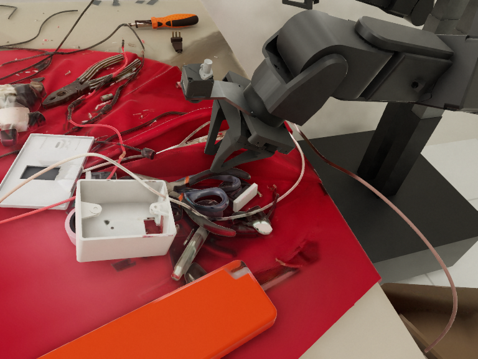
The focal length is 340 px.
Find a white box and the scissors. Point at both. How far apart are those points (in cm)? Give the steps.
White box: pixel (104, 204), depth: about 41.1 cm
Scissors: pixel (188, 194), depth: about 43.9 cm
Gap across the image: about 9.8 cm
Depth gap = 43.9 - 41.1 = 2.8 cm
Distance = sqrt(gap across the image^2 + depth gap^2) = sqrt(9.8^2 + 2.8^2) = 10.2 cm
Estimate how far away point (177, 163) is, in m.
0.475
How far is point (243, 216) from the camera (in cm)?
43.4
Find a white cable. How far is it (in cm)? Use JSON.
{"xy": [101, 165], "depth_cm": 46.4}
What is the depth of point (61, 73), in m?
0.663
